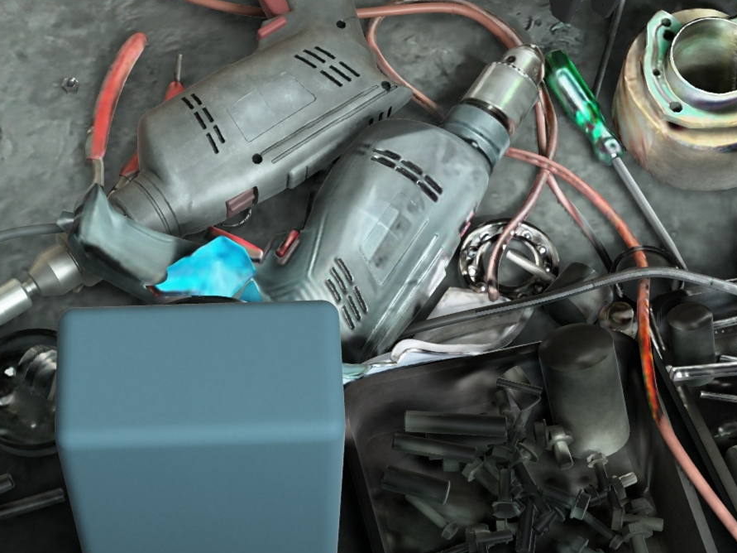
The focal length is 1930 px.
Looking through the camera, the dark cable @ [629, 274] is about 111.8 centimetres away.
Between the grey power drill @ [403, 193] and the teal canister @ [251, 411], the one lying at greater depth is the grey power drill.
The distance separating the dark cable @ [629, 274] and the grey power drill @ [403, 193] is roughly 13.9 centimetres.
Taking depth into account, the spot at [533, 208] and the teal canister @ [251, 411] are 39.7 centimetres apart.
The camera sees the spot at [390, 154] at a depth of 113.0 centimetres.
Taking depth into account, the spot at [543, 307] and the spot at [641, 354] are 9.2 centimetres apart.
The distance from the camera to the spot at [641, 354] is 108.9 centimetres.
